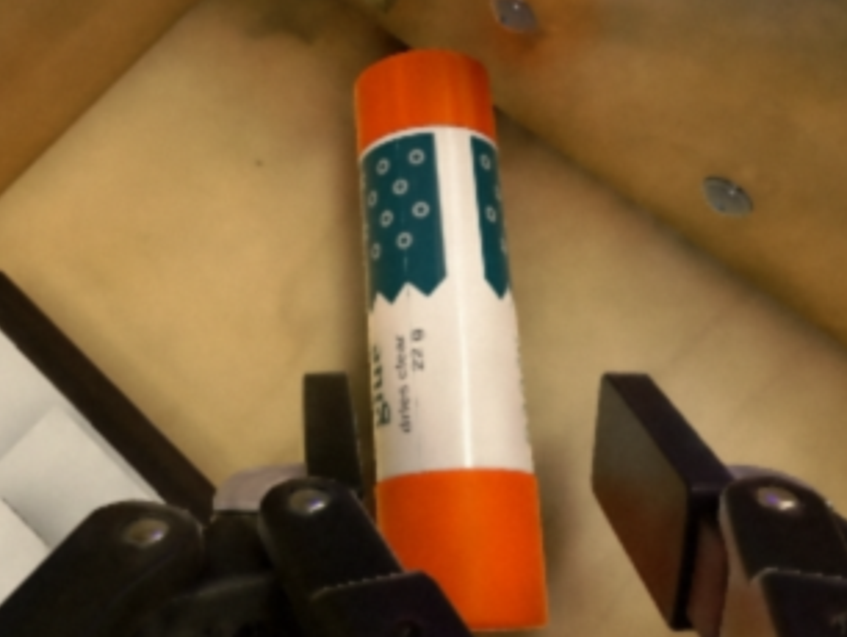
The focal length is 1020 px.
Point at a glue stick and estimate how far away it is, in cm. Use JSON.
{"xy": [435, 422], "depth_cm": 16.7}
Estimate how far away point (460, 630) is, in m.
0.090
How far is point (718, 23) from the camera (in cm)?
15.1
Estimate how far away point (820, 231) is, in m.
0.172
